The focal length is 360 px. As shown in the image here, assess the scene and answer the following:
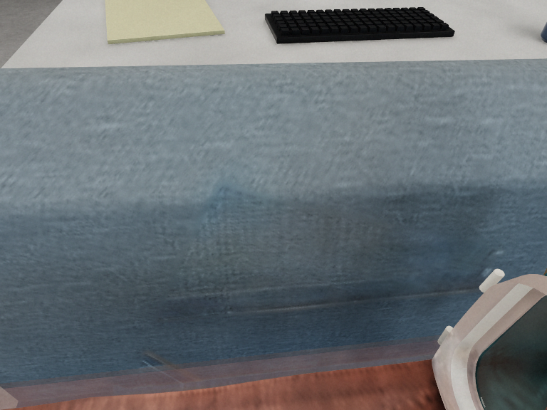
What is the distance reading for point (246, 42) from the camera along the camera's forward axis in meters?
0.666

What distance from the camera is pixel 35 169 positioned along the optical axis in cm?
25.9

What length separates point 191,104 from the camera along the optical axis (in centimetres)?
28.0

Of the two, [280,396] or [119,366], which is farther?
[119,366]

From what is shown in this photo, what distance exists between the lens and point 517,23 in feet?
2.596

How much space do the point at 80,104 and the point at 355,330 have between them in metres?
0.361

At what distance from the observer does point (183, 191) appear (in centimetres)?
26.7

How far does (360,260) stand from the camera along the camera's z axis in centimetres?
33.3

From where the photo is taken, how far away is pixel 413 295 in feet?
1.256

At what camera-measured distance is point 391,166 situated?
0.940 feet

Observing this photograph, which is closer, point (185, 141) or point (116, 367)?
point (185, 141)

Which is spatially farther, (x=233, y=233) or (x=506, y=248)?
(x=506, y=248)

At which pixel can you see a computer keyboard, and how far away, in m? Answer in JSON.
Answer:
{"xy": [318, 20], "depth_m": 0.701}

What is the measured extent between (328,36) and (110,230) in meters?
0.565

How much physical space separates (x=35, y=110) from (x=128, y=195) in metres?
0.095

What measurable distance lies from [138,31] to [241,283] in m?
0.557

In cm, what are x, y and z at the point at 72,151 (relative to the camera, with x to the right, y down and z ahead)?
(-14.7, -3.9, 26.4)

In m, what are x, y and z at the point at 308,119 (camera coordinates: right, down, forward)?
(0.027, -0.068, 0.287)
